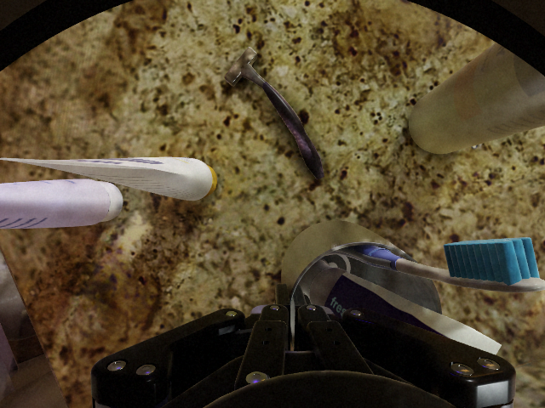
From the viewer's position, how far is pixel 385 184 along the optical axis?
0.861 ft

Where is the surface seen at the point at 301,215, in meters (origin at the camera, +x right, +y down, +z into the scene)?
(0.025, 0.010, 0.266)

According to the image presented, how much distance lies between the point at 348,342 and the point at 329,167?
0.187 meters

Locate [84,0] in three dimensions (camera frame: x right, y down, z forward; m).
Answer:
(-0.009, -0.009, 0.014)

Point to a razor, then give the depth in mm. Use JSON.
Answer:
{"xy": [233, 77], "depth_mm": 254}

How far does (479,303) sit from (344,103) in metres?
0.209

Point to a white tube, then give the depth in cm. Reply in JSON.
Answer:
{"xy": [174, 177], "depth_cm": 13.6}

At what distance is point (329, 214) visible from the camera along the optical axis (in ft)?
0.870

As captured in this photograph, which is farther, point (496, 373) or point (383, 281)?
point (383, 281)

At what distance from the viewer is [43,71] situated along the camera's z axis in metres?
0.270

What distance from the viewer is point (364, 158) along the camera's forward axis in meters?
0.262

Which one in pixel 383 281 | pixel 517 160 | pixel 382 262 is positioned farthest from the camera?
pixel 517 160

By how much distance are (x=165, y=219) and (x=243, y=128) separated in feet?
0.350

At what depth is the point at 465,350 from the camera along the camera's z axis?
0.098m

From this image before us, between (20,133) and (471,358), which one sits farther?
(20,133)

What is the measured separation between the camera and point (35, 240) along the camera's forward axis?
27.6 centimetres

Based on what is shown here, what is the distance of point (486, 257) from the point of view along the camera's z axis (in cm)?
8.0

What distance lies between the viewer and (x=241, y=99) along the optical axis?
0.264 metres

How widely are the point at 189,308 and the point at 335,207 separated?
0.522ft
